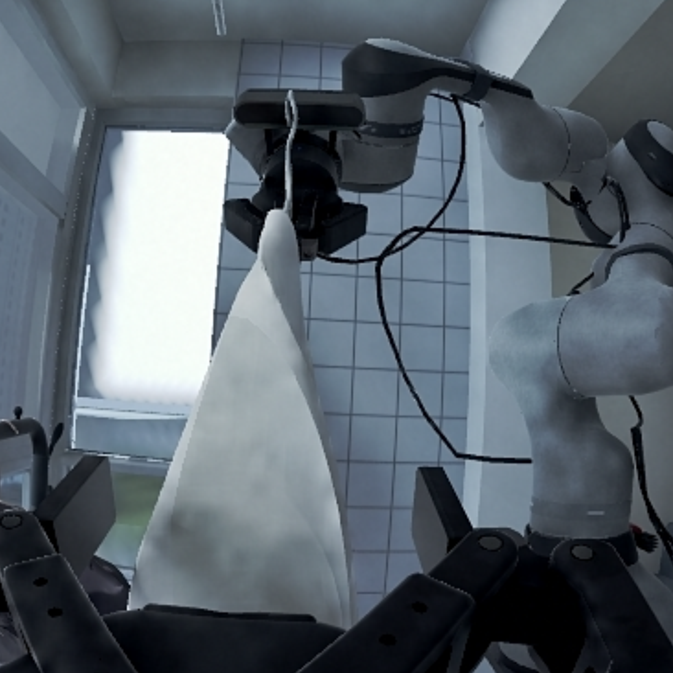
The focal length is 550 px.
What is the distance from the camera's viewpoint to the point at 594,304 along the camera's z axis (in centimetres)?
49.3

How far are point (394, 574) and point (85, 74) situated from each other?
203.8 cm

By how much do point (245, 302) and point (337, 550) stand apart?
0.076 m

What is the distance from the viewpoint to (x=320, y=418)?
14.6 cm

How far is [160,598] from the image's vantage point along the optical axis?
155 mm

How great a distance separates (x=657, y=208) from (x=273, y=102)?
0.512 metres

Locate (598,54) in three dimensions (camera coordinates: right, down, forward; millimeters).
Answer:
(745, -774, 1268)

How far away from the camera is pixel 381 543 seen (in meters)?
1.718

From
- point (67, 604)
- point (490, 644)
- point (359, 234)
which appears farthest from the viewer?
point (359, 234)

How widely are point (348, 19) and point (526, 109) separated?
1.441 metres

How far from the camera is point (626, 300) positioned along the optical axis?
463 millimetres

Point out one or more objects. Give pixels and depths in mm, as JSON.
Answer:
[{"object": "white sweatshirt", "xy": [236, 477], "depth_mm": 149}]

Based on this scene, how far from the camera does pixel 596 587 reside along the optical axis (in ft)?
0.278

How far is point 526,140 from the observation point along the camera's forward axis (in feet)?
2.102

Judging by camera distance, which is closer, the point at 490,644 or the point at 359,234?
the point at 490,644

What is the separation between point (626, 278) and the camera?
1.639 feet

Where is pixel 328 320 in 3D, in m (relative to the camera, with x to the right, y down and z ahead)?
(-0.027, -0.051, 1.781)

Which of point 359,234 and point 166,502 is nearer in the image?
point 166,502
